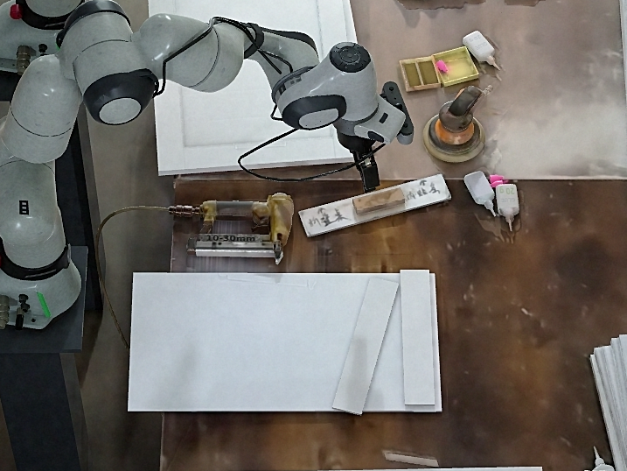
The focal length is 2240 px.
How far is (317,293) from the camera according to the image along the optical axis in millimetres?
4135

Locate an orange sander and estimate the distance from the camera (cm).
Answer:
[455,139], 429.9 cm

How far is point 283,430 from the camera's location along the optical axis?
3983 mm

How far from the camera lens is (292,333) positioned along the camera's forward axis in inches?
160.79

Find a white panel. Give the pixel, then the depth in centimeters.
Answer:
[257,366], 404.4 centimeters

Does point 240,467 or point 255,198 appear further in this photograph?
point 255,198

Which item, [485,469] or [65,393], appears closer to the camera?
[485,469]

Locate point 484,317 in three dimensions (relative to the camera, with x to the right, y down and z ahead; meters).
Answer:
(0.316, 0.151, 4.118)

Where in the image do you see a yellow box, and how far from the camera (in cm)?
(458, 66), 444.5 cm

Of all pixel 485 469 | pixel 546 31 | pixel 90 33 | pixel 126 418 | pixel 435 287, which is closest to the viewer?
pixel 90 33

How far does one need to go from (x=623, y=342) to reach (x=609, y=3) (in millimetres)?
870

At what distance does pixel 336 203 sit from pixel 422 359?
381 millimetres

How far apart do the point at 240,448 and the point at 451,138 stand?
30.15 inches

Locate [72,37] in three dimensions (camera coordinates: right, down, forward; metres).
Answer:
(-0.392, -0.321, 3.627)

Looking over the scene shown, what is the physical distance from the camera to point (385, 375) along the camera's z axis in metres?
4.040

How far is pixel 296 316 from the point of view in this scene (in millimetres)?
4106

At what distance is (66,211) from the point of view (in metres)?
4.796

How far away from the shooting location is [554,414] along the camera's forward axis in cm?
400.2

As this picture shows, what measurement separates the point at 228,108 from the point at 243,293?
420 mm

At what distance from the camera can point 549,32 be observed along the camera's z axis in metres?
4.497
